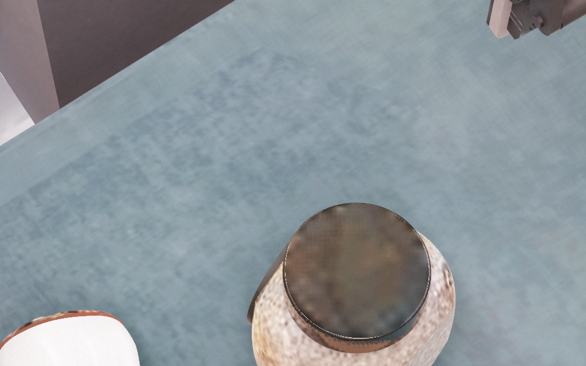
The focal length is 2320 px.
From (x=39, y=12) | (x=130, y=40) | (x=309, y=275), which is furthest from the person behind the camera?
(x=130, y=40)

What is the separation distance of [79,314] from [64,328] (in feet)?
0.044

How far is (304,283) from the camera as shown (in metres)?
1.000

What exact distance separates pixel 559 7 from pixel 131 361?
0.354 metres

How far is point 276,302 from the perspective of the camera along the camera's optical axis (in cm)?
102.4

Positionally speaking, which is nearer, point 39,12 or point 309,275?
point 309,275

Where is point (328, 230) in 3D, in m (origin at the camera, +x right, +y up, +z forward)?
(0.015, -0.021, 1.010)

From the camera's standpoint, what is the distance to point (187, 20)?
138.9 centimetres

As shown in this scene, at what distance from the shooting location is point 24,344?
1031 millimetres

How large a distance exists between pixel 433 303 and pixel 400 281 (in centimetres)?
3.0

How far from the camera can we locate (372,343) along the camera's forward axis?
0.996m

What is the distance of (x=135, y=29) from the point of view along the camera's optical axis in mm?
1360

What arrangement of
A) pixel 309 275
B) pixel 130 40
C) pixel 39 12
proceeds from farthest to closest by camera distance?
pixel 130 40 > pixel 39 12 > pixel 309 275

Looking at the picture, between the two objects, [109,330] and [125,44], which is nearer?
[109,330]

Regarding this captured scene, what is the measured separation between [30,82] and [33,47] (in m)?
0.082

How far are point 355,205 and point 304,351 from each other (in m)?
0.068

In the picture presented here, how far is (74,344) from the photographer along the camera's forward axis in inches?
40.44

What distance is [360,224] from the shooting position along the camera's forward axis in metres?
1.011

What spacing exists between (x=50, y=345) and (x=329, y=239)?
5.25 inches

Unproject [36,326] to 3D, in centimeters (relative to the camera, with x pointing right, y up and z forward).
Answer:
(-11.4, -6.4, 103.4)

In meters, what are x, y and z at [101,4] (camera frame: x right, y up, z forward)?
(-0.108, 0.101, 1.310)

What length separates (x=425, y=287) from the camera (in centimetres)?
100.0

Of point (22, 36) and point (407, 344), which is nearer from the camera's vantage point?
point (407, 344)
